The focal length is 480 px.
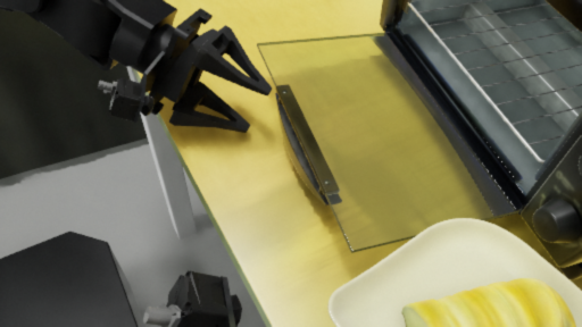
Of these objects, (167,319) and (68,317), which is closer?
(167,319)

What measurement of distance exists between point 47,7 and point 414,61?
394 millimetres

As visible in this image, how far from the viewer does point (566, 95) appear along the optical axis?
19.42 inches

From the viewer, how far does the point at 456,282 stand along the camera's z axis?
0.316 metres

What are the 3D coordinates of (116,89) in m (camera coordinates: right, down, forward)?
(-0.144, -0.061, 0.393)

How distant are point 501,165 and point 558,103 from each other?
0.106 m

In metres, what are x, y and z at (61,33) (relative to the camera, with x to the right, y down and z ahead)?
(-0.223, -0.127, 0.463)

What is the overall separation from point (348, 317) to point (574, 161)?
216mm

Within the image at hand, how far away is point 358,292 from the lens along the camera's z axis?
297 mm

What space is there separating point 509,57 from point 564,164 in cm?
21.7

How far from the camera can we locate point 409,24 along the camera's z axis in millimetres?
596

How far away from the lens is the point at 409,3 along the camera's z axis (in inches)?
21.51

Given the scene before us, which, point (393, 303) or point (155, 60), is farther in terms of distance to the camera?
point (155, 60)

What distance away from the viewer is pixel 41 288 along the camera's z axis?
92.2 centimetres

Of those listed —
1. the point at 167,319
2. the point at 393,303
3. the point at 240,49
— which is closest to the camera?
the point at 167,319

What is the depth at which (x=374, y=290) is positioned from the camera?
11.88 inches

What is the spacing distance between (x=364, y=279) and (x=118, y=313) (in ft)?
2.410

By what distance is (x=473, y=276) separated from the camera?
0.320 metres

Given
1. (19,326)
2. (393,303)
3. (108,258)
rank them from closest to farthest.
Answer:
(393,303) → (19,326) → (108,258)

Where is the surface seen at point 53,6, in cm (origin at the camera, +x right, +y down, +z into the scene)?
(-22.4, -14.9, 45.0)

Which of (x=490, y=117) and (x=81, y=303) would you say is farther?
(x=81, y=303)

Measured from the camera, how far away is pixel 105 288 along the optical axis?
927mm

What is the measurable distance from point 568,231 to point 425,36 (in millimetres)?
303
